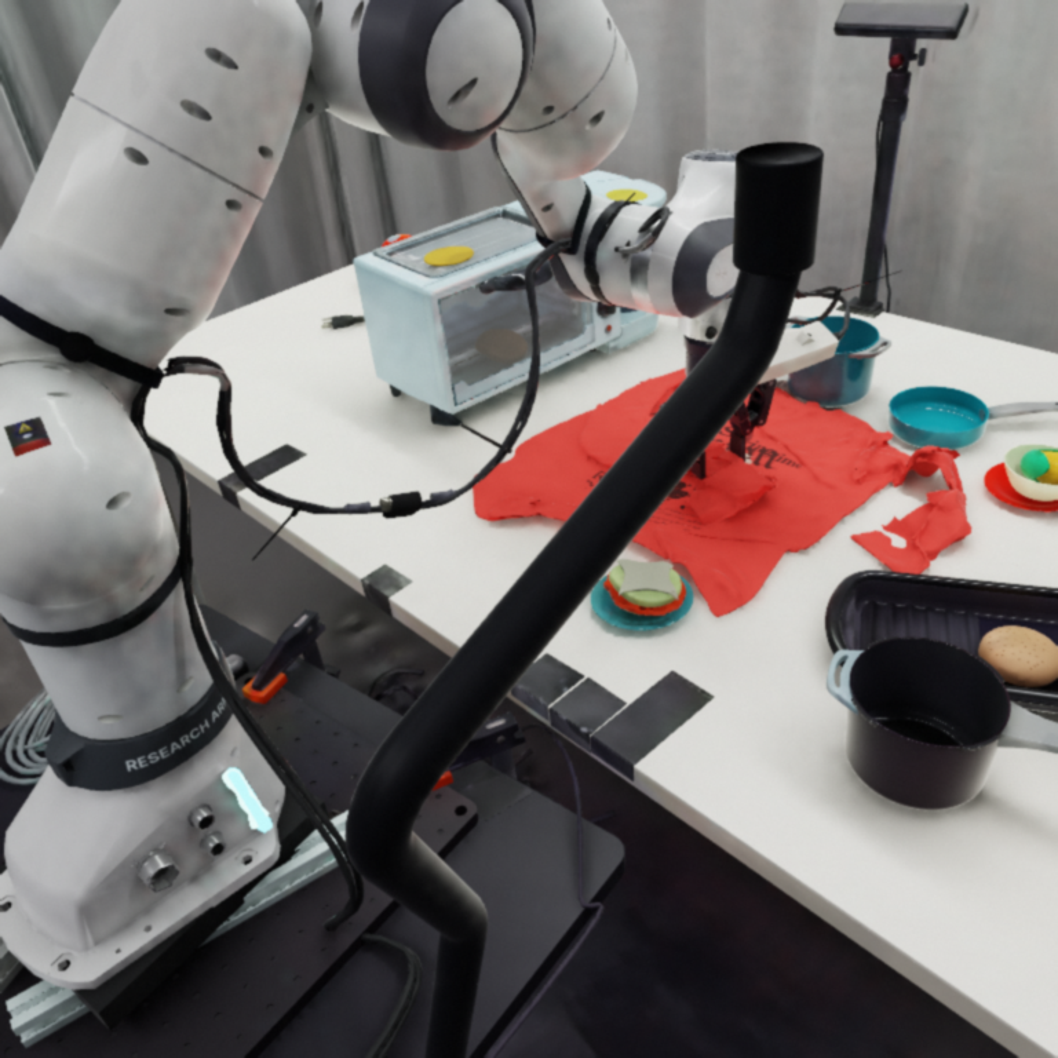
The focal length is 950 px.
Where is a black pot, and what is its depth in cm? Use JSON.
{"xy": [919, 736], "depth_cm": 78.6}
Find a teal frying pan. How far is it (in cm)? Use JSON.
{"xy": [930, 419], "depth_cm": 118.6}
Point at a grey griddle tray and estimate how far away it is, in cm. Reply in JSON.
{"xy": [495, 239], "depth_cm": 130.1}
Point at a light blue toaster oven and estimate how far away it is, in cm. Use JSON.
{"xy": [423, 338], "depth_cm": 121.3}
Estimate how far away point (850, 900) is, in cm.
67.7
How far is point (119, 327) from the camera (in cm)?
54.7
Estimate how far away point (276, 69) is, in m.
0.51
